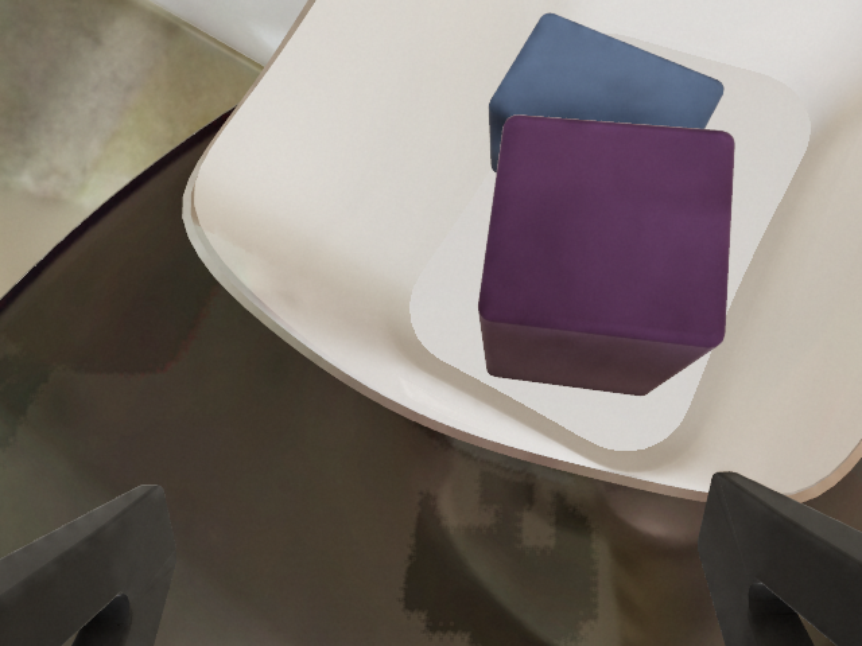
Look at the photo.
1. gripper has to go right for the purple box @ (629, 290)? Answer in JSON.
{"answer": true}
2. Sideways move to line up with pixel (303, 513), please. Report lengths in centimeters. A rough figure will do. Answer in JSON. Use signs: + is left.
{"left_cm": 5}
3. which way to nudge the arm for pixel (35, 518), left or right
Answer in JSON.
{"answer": "left"}
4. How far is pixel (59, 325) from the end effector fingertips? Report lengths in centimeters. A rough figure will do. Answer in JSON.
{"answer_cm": 25}
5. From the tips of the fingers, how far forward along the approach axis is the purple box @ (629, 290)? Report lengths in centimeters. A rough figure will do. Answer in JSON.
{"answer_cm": 8}
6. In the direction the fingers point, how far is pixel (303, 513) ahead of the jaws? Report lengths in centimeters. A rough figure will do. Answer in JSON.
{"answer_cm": 13}
